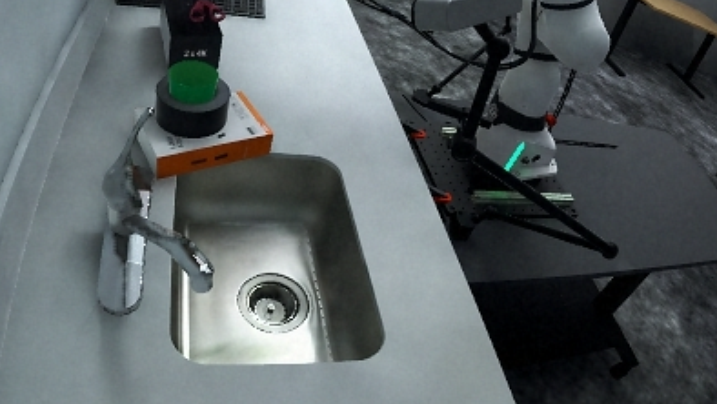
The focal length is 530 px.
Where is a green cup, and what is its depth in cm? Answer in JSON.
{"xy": [202, 80], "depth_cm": 80.1}
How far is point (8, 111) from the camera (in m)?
0.528
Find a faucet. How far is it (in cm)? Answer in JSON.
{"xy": [191, 259], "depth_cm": 47.5}
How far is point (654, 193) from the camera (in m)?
1.362
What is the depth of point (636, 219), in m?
1.231
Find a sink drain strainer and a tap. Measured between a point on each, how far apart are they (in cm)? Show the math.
Sink drain strainer: pixel (261, 303), depth ≈ 84.2 cm
Tap: pixel (117, 288), depth ≈ 56.9 cm
Offset across the image ≈ 14.6 cm
Depth offset = 84.2 - 56.9 = 27.3 cm
Total distance = sqrt(offset across the image^2 + depth offset^2) = sqrt(14.6^2 + 27.3^2) = 31.0 cm
